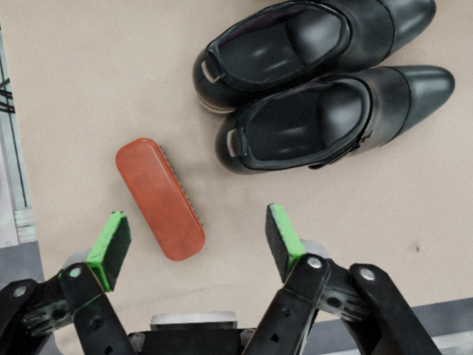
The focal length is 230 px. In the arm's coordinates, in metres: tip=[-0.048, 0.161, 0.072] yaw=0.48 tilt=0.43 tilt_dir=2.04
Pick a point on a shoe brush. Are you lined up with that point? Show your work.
Shoe brush: pixel (174, 210)
Spot straight below the gripper: (200, 183)
Offset right in the picture ≈ -0.028 m
Offset up in the picture ≈ -0.023 m
Picture right, in the arm's axes = (cos(yaw), sin(yaw)) = (cos(0.48), sin(0.48)) = (0.887, 0.462)
Picture up, in the arm's axes = (-sin(yaw), cos(yaw)) = (-0.462, 0.887)
Move = offset right × picture right + offset up × picture up = -0.028 × (0.887, 0.462) + (-0.023) × (-0.462, 0.887) = (-0.014, -0.033) m
Goal = tip + move = (-0.048, 0.161) + (-0.014, -0.033) = (-0.062, 0.128) m
Length of the move = √((-0.014)² + (-0.033)²) = 0.036 m
Lined up (within 0.02 m)? 0.036 ≥ 0.02, so no
